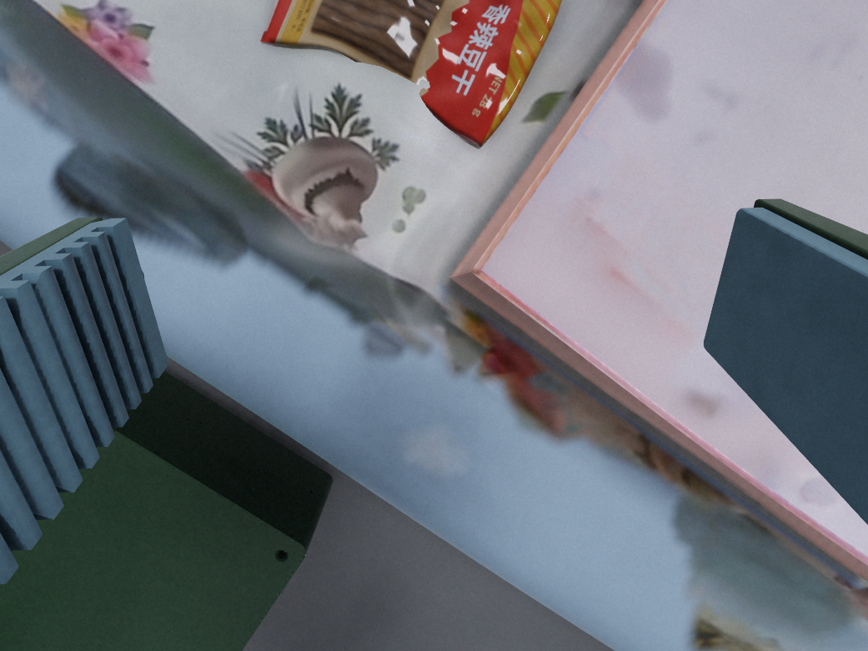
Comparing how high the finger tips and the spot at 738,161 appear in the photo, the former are lower.
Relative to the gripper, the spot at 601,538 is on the right.
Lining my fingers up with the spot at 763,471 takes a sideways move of 0.187 m to the right.
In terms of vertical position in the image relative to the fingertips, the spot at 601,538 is further down.
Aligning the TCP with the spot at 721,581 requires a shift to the right.
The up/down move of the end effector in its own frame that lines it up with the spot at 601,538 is 0.208 m down.
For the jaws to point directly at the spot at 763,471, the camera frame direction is down.
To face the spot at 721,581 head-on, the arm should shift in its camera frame down.
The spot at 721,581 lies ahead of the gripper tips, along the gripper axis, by 0.126 m.
